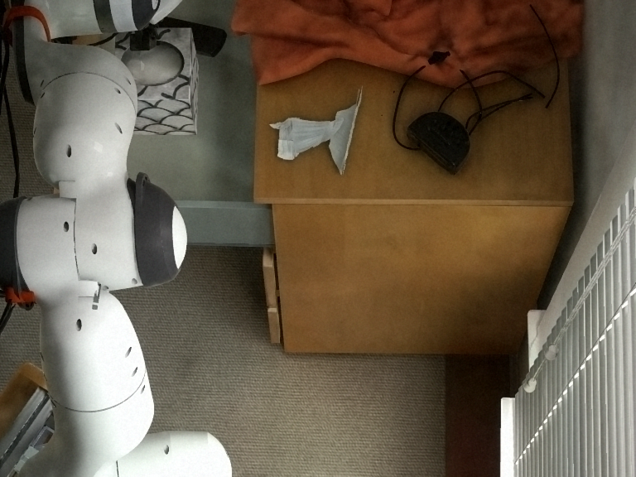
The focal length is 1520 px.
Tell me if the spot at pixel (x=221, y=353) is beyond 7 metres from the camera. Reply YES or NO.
NO.
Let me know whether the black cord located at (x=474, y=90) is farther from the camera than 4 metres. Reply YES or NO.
NO.
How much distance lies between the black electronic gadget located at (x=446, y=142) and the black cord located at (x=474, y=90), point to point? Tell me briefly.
That's roughly 0.10 metres.
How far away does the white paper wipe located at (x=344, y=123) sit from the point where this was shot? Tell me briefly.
Roughly 2.32 metres from the viewpoint.
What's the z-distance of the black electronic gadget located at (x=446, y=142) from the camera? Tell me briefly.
It's about 2.27 metres away.
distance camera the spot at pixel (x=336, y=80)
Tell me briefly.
It's about 2.36 metres away.
